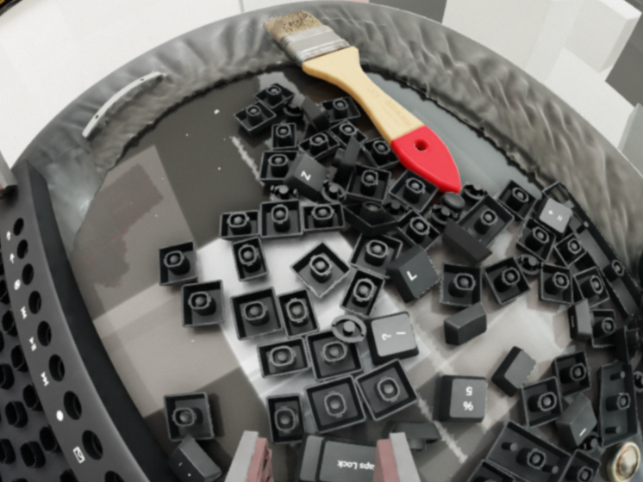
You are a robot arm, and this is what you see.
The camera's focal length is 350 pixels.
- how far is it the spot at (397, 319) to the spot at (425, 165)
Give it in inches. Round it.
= 3
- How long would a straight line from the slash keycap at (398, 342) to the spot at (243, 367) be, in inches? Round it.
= 2
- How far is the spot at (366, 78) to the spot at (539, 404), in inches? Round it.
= 7
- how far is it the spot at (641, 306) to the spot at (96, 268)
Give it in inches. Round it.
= 10
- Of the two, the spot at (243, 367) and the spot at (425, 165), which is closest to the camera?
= spot at (243, 367)
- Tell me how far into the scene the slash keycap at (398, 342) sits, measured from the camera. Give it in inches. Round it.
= 5
